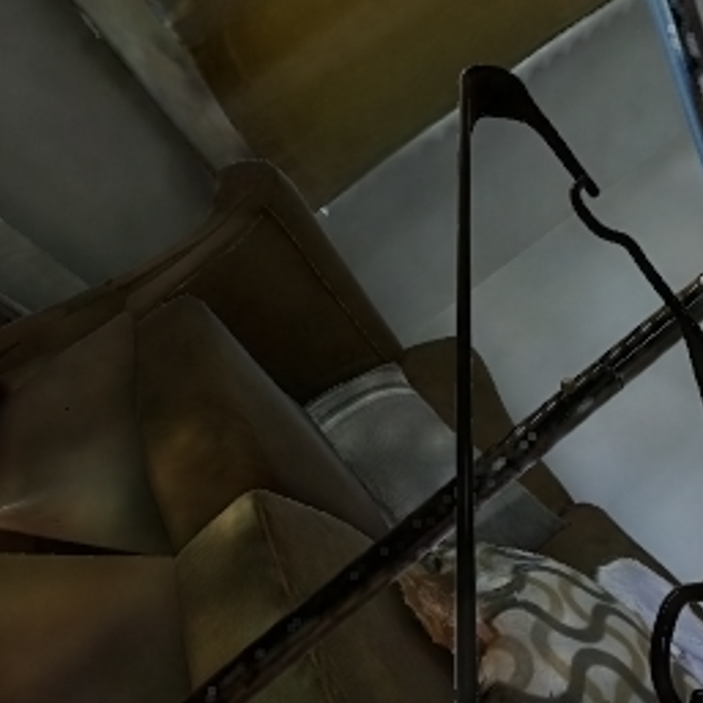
sensor-to-pixel [272, 214] distance:
109.4 cm
the black clothes hanger at [493, 97] or pixel [269, 72] farther away:
pixel [269, 72]
pixel [340, 417] camera distance:
124.7 cm
far object pixel [597, 521] vs pixel [351, 337]:
pixel [351, 337]
pixel [190, 433] camera depth:
75.2 cm
estimated 3D distance, the black clothes hanger at [493, 97] to pixel [269, 72]:
106.8 cm
